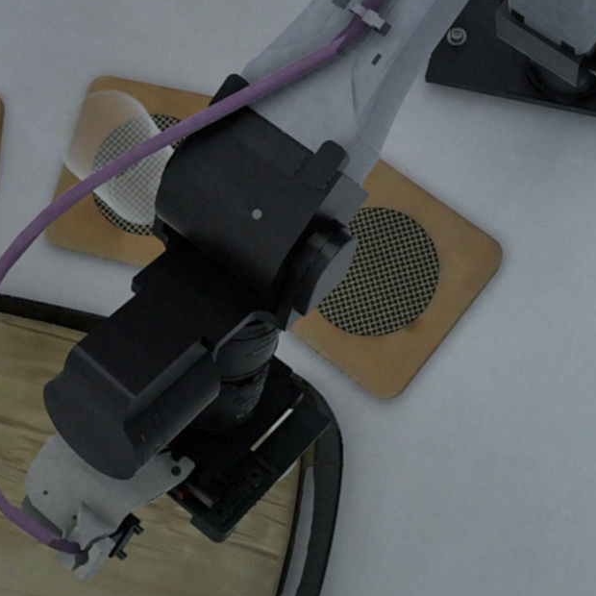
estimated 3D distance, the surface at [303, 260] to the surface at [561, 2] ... 31.1 cm.
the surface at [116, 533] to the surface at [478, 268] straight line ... 41.3 cm.
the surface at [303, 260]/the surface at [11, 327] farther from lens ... The surface at [11, 327].
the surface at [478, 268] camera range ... 92.7 cm.
